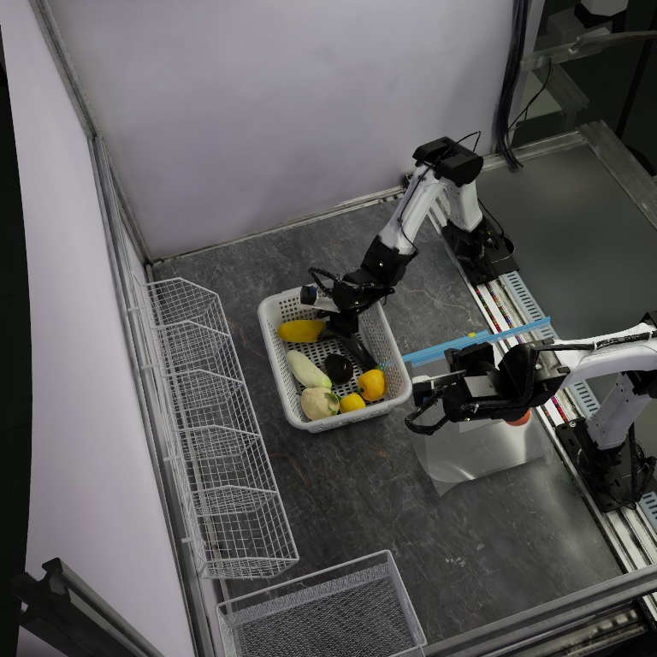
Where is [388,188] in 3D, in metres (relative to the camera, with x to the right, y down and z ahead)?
(0.168, -0.390, 2.045)

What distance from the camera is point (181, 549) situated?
41.84 inches

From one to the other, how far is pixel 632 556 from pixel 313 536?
0.609 m

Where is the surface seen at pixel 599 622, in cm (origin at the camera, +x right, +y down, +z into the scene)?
(50.3, 54.6, 136.2)

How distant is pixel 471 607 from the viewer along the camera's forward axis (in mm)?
1353

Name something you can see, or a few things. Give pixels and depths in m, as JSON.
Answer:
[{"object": "yellow long squash", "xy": [298, 334], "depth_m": 1.669}, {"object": "cream-colored vegetable", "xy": [317, 410], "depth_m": 1.533}, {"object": "yellow fruit", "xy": [372, 386], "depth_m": 1.561}, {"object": "black avocado", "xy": [341, 367], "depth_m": 1.595}, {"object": "pale elongated vegetable", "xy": [309, 375], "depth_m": 1.607}, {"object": "white wire basket", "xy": [198, 538], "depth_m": 1.042}]

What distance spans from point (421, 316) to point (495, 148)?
0.603m

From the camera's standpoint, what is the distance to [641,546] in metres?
1.399

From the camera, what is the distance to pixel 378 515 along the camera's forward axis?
4.807ft

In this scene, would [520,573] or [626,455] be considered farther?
[626,455]

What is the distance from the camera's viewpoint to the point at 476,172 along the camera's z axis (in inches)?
59.09

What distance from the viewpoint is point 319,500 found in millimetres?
1492

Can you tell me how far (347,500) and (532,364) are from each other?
0.606m

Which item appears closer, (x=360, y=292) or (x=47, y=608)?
(x=47, y=608)

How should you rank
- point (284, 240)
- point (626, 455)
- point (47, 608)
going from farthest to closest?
1. point (284, 240)
2. point (626, 455)
3. point (47, 608)

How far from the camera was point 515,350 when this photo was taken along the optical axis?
1.080 meters

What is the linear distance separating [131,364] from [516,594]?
81.7 centimetres

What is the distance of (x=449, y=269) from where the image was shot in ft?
5.942
